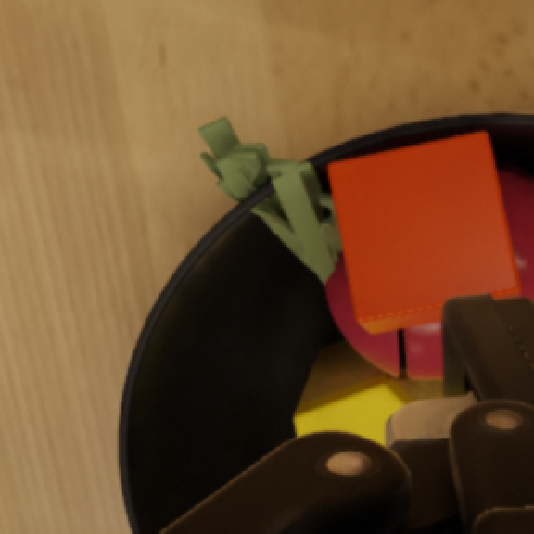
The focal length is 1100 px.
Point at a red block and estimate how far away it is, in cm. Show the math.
Pixel: (423, 197)
Opposite edges: (343, 250), (506, 216)
Span in the image = sqrt((506 - 343)**2 + (250 - 216)**2) = 167 px
True span ~ 3.2 cm
Depth = focal length * true span / span in the image = 1100 * 3.2 / 167 = 21.1 cm
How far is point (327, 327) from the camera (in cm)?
30.6
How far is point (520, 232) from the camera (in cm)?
24.1
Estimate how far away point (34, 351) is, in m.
0.322
